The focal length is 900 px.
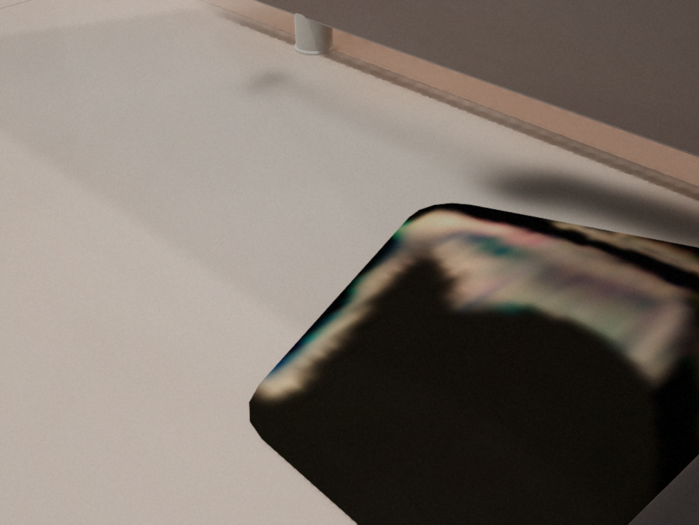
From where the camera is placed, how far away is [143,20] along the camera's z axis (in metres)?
0.543

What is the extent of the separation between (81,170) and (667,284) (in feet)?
0.800

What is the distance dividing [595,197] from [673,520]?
0.207 metres

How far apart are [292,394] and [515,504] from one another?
0.247 feet

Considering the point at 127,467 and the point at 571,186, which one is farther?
the point at 571,186

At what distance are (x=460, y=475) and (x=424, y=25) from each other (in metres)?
0.248

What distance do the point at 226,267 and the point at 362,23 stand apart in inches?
7.12

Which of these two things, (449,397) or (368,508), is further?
(449,397)

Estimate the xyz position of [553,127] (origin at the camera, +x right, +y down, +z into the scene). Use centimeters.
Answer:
(9.4, -6.2, 41.8)

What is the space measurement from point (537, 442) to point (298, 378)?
0.075m

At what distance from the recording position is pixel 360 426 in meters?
0.260

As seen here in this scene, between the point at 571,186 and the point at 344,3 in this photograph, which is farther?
the point at 344,3

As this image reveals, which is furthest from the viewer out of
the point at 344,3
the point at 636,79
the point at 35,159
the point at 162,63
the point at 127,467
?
the point at 162,63

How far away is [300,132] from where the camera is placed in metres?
0.418

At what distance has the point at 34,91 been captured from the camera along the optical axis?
461 millimetres

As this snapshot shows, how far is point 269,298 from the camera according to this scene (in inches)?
12.39

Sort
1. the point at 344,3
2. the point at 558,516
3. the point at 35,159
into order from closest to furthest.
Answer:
the point at 558,516
the point at 35,159
the point at 344,3

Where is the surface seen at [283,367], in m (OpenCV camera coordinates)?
(-0.021, 0.033, 0.285)

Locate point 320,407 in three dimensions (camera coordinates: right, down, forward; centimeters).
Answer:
(-0.9, 4.3, 26.8)

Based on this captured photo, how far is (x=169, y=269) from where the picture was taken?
1.083 ft

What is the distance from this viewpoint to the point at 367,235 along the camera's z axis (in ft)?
1.138

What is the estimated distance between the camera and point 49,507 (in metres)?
0.241

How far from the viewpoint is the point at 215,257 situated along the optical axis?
336mm
